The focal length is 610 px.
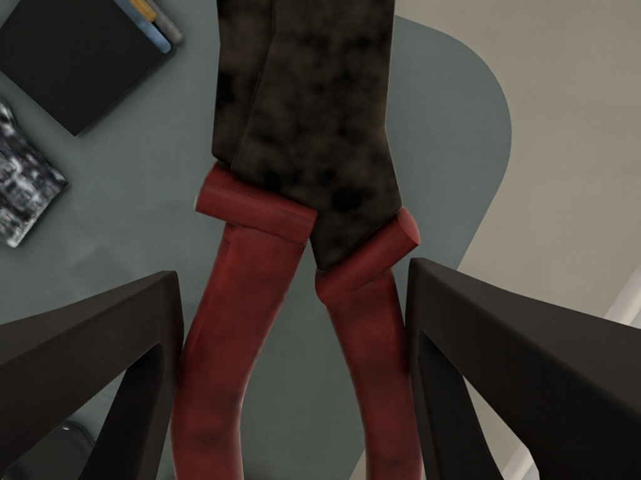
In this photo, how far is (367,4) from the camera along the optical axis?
0.262ft

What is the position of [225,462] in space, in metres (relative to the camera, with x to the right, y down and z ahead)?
(-0.018, 0.043, 0.116)

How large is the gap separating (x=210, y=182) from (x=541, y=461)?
59 mm

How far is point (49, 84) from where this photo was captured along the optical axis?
14.6 centimetres

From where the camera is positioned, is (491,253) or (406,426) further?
(491,253)

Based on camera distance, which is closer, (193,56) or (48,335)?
(48,335)

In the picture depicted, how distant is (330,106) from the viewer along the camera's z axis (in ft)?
0.282

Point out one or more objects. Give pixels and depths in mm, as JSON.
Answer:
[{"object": "red handled pliers", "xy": [268, 117], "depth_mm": 87}]

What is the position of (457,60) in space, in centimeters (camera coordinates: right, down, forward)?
(3.3, -4.4, 14.8)

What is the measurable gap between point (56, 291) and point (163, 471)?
0.251ft

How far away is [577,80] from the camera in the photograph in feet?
0.492

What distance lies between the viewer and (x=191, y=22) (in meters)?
0.143

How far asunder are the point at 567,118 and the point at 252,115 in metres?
0.100

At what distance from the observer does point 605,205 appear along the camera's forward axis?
0.166 m

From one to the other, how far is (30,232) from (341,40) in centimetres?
12.2

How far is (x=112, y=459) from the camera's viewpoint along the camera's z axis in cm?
9.0

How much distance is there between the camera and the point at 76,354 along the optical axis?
0.068 m

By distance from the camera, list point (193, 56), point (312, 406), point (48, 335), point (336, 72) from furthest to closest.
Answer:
1. point (312, 406)
2. point (193, 56)
3. point (336, 72)
4. point (48, 335)
